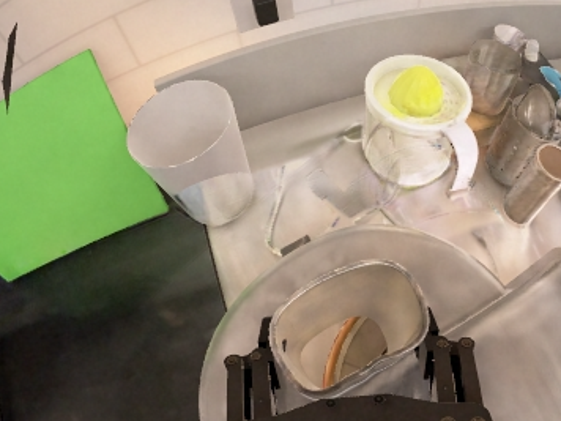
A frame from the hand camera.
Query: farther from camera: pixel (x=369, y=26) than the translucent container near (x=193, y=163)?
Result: Yes.
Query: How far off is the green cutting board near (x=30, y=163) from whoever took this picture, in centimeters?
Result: Approx. 52.9 centimeters.
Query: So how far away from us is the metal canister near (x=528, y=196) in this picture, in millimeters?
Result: Approx. 475 millimeters.
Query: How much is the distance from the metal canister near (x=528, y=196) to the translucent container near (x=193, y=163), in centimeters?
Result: Approx. 46.2 centimeters.
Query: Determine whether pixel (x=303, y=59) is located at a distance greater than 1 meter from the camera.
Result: No.
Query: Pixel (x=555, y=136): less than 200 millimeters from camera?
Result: No.
